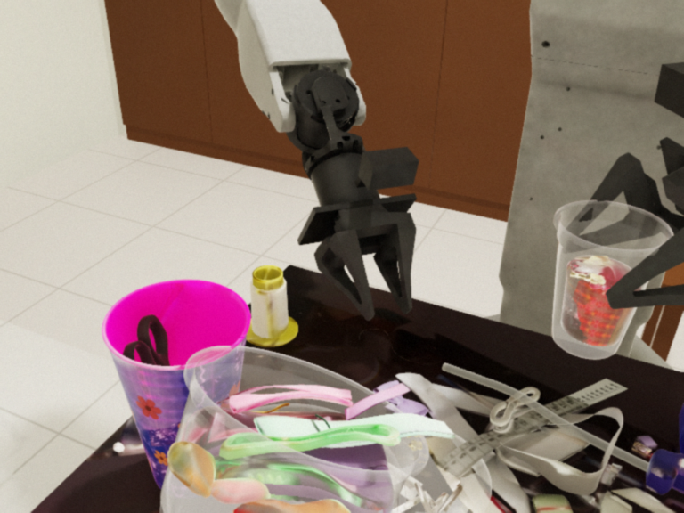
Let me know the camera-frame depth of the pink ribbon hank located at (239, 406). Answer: 39.4 cm
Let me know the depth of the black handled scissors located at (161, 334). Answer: 49.0 cm
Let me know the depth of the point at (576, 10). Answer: 61.8 cm
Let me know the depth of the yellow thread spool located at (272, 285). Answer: 64.4 cm
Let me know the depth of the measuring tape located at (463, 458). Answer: 53.2 cm
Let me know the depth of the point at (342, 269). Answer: 62.8 cm
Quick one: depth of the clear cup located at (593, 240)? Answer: 48.8 cm
